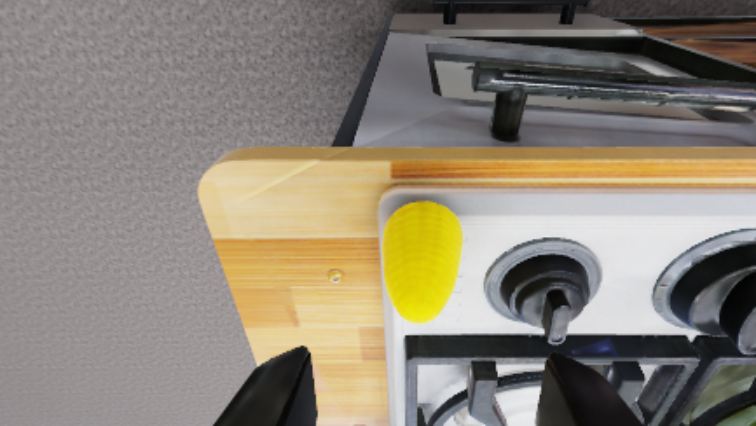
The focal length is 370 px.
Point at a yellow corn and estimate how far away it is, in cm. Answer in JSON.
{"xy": [416, 295], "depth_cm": 10.8}
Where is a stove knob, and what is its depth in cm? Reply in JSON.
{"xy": [753, 311], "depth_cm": 13.5}
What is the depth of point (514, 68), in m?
0.176
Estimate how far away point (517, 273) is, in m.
0.146
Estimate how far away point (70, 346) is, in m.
1.037
